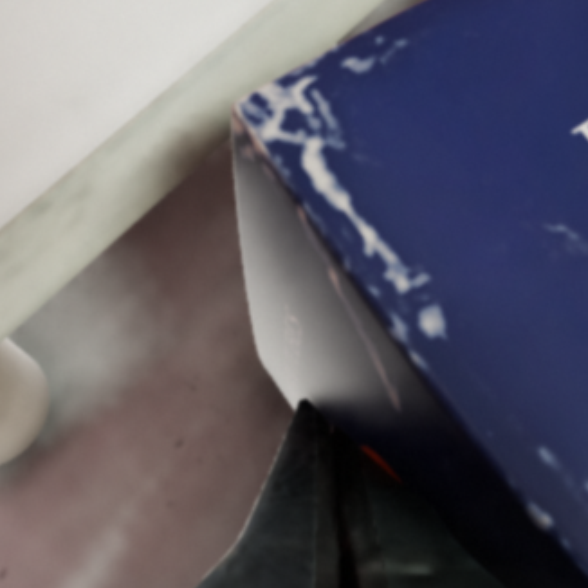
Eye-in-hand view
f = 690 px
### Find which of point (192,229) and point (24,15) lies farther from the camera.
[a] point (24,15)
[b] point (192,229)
b

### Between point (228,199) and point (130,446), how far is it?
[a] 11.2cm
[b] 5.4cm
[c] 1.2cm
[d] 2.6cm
b

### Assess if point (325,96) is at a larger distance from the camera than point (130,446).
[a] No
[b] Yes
a

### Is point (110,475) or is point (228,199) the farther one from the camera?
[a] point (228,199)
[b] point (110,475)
a

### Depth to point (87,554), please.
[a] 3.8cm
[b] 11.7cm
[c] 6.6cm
b

